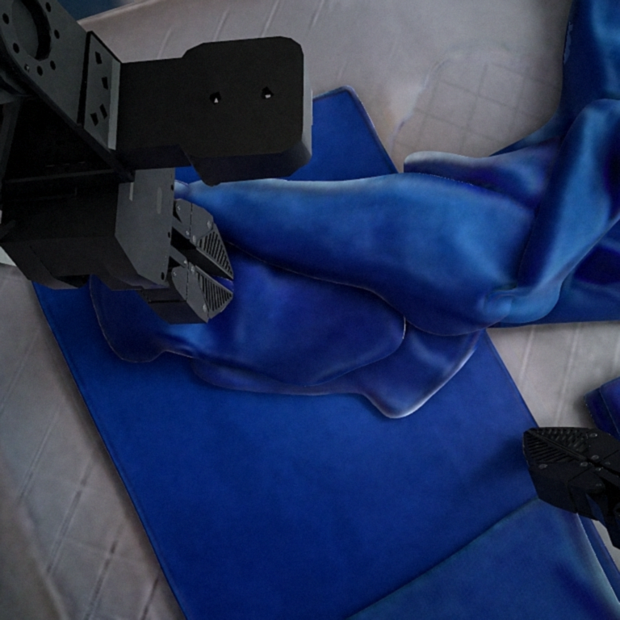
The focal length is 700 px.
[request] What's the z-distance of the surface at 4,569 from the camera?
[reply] 18.1 in
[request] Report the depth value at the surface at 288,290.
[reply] 19.0 in
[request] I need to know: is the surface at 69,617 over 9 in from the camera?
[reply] yes
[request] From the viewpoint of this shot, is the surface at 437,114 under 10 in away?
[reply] no
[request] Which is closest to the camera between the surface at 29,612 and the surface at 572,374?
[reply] the surface at 29,612
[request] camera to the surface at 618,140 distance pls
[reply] 20.4 in
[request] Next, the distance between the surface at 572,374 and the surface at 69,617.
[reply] 15.9 in
